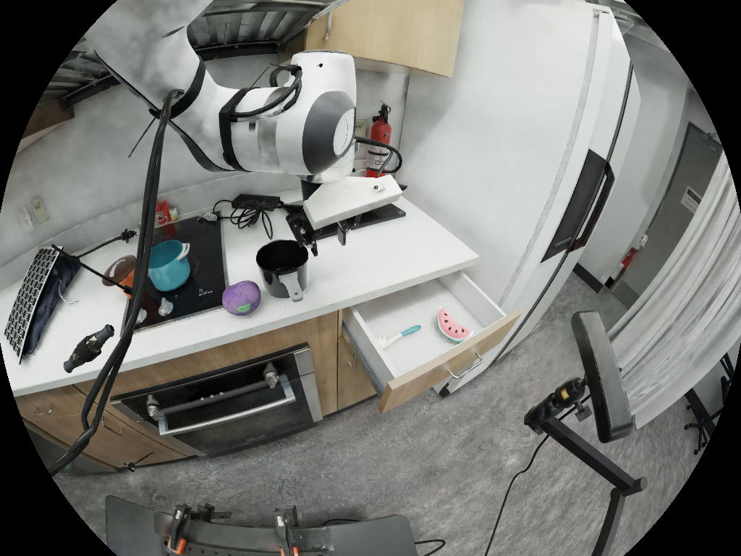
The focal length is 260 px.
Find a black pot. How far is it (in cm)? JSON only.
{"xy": [281, 267], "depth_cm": 60.6}
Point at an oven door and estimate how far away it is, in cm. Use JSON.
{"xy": [211, 421], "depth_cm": 54.4}
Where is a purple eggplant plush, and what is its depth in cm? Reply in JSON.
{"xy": [245, 293], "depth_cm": 46.1}
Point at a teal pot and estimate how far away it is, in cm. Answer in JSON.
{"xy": [171, 275], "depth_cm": 47.0}
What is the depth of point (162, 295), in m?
0.483
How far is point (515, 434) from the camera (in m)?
1.106
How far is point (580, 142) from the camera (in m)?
0.421
